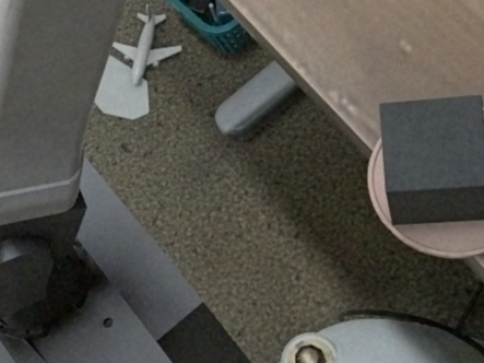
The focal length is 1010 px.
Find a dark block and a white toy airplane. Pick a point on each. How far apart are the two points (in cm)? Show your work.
Dark block: pixel (447, 163), depth ≈ 52.1 cm
White toy airplane: pixel (138, 55), depth ≈ 167.5 cm
Difference in the image plane ≈ 20.9 cm
Depth difference = 167.5 - 52.1 = 115.4 cm
Distance = √(difference in the image plane² + depth difference²) = √(20.9² + 115.4²) = 117.3 cm
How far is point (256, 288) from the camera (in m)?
1.465
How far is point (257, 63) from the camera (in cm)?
163.5
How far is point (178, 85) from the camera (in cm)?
165.5
